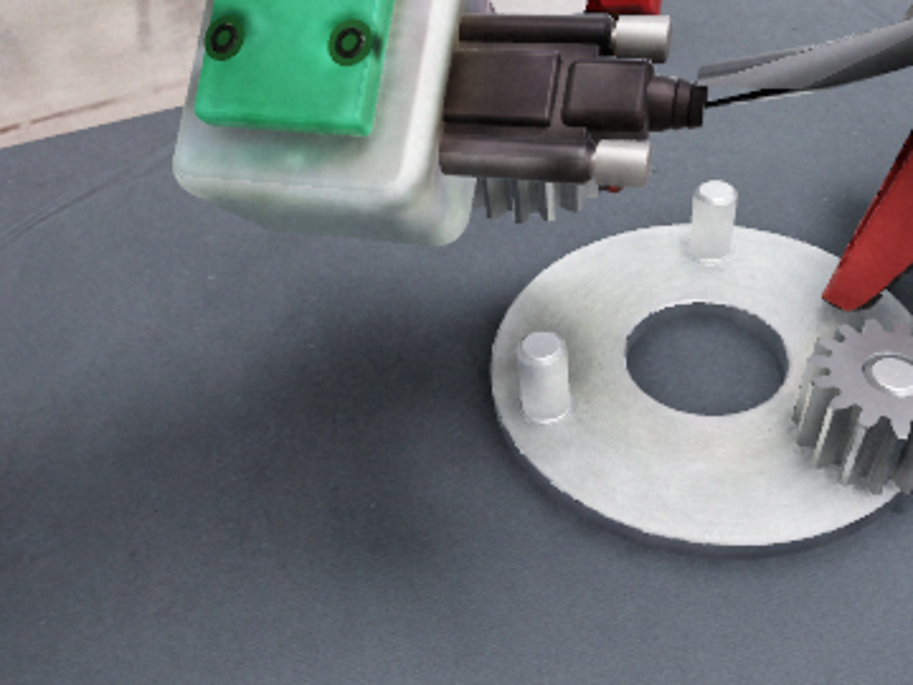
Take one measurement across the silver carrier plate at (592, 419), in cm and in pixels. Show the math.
Physical size ≈ 13.5 cm
Edges: (540, 274), (890, 509)
Apparent size = sqrt((890 - 540)^2 + (509 - 274)^2) = 422 px
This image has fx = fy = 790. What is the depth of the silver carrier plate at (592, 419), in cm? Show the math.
Distance from the camera = focal length * physical size / apparent size = 790 * 13.5 / 422 = 25.3 cm
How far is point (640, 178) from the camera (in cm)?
10.5
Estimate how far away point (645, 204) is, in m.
0.323
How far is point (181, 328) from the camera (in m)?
0.299
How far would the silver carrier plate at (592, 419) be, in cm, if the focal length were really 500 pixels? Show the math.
Distance from the camera = focal length * physical size / apparent size = 500 * 13.5 / 422 = 16.0 cm
